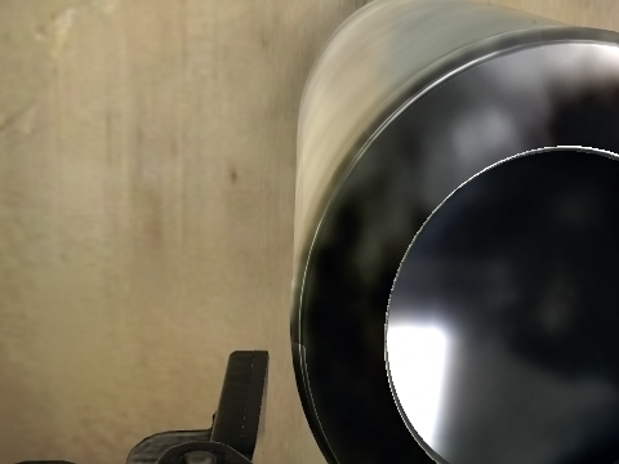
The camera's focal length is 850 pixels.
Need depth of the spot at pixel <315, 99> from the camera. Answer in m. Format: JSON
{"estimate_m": 0.210}
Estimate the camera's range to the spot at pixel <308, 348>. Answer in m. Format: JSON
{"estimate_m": 0.135}
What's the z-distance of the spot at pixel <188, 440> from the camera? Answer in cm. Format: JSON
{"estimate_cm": 12.6}
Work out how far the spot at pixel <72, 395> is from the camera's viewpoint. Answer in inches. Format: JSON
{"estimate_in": 12.3}
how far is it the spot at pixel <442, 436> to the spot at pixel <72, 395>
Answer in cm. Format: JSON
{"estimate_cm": 20.3}
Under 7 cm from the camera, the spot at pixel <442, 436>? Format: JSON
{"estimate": false}
